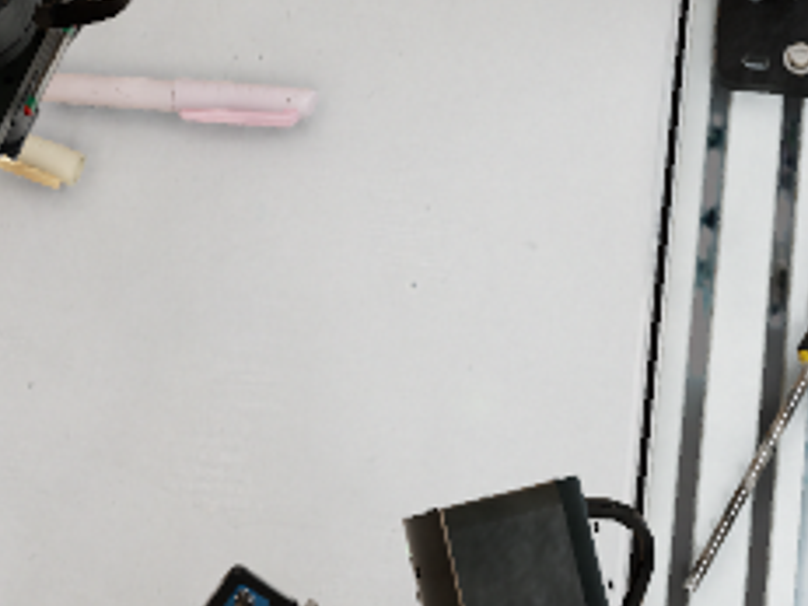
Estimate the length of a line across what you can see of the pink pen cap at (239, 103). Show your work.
Real span: about 5.6 cm
Edges: (173, 98), (314, 109)
Span in the image = sqrt((314 - 173)^2 + (109 - 98)^2) = 141 px
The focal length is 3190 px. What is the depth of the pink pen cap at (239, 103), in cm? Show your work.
Depth = focal length * real span / span in the image = 3190 * 5.6 / 141 = 126.7 cm
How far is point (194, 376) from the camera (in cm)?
123.9
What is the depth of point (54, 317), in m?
1.244
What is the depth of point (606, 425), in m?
1.248
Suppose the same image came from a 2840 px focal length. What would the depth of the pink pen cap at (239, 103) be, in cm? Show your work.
Depth = focal length * real span / span in the image = 2840 * 5.6 / 141 = 112.8 cm
